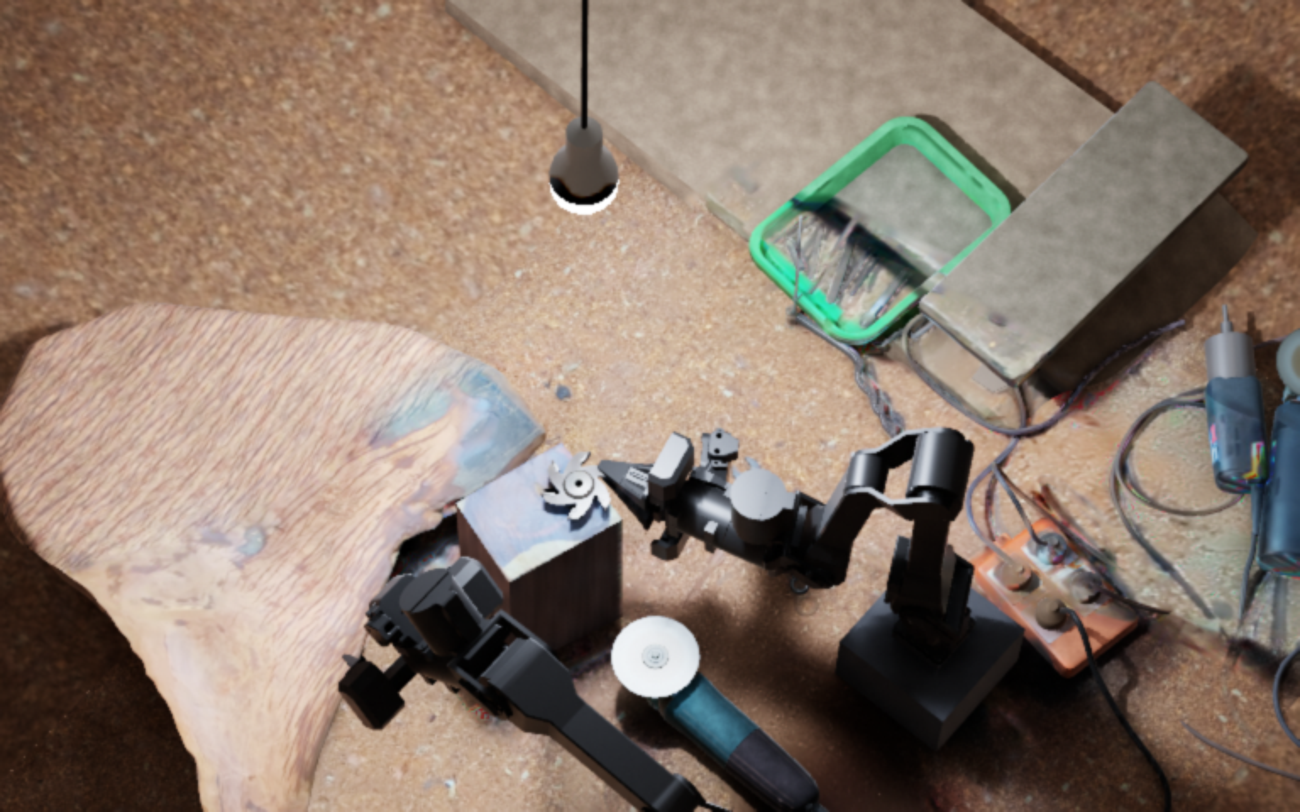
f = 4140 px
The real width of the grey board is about 0.15 m.
